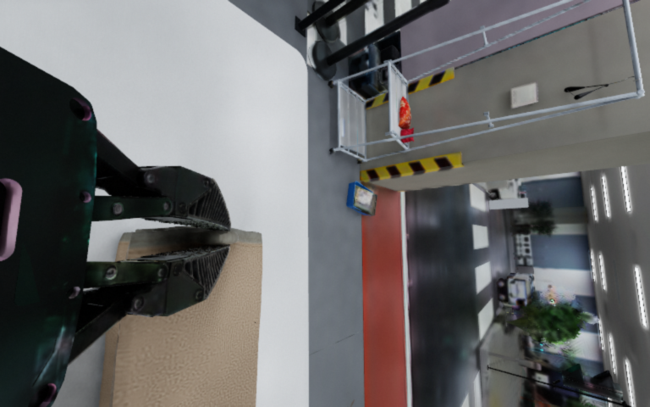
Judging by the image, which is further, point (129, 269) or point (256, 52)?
point (256, 52)

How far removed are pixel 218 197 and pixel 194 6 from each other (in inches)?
15.80

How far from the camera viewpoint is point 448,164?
180.1 centimetres

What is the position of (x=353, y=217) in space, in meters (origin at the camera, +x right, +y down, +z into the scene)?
(0.232, 0.114, 2.139)

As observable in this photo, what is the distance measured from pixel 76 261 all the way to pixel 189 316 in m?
0.147

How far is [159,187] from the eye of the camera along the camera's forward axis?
11.5 centimetres

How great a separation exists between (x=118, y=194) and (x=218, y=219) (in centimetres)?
7.3

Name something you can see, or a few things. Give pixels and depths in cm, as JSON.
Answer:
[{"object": "snack bag", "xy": [404, 119], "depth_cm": 181.2}, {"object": "rack", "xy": [349, 128], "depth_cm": 205.3}, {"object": "blue bin", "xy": [363, 203], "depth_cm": 208.7}, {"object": "black bar", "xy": [343, 52], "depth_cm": 185.9}]

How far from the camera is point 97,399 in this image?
287 mm

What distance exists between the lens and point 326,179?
1906 mm

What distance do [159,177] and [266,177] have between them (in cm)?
37.3

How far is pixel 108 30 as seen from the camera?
1.047ft

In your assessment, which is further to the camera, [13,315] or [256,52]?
[256,52]

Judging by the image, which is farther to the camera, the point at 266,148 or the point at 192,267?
the point at 266,148

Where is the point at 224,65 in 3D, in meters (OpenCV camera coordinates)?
(-0.167, -0.229, 0.436)

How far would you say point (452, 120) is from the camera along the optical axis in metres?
1.828

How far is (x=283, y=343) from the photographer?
0.486 meters

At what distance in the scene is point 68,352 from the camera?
6.5cm
